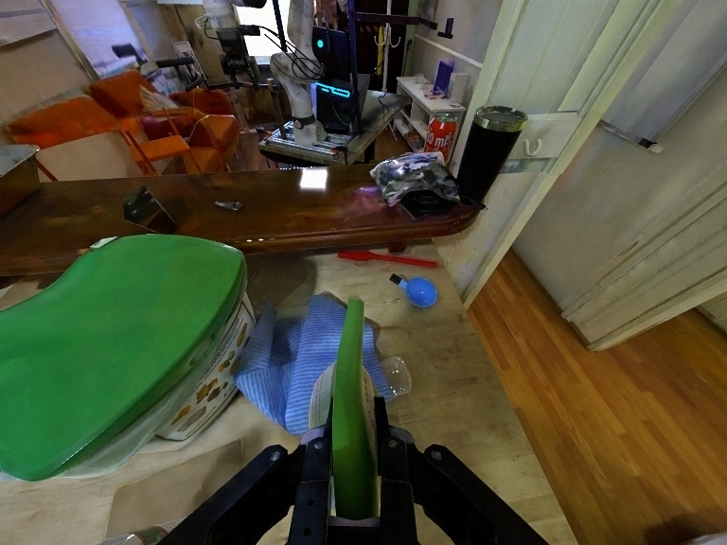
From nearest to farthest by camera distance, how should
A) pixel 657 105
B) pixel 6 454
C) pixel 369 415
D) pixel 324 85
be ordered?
pixel 369 415 → pixel 6 454 → pixel 657 105 → pixel 324 85

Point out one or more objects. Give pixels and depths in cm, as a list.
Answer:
- closet door [688, 254]: 97.7 cm
- green-lidded bin [129, 290]: 28.3 cm
- crumpled bag [410, 180]: 47.1 cm
- black tumbler [481, 143]: 44.1 cm
- red soda can [442, 131]: 54.6 cm

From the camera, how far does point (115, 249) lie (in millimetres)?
325

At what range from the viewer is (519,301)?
5.366 ft

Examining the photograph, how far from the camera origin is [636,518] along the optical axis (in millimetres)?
969

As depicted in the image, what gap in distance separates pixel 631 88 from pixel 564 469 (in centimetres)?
175.0

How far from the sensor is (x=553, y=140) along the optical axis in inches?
22.88

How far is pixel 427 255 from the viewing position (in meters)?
0.655

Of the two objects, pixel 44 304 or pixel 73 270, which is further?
pixel 73 270

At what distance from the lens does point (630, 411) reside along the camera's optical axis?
1218 millimetres

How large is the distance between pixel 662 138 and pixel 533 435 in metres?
1.434

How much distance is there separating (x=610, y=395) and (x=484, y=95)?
1.652m

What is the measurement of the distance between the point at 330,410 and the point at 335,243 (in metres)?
0.387

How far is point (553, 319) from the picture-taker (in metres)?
1.550

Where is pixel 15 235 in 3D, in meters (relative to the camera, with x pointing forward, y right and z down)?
(0.456, -0.662, -0.071)

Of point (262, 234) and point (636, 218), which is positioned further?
point (636, 218)

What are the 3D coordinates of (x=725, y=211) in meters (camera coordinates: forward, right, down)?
(0.872, 1.316, -0.222)

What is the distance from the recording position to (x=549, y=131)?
1.851 feet
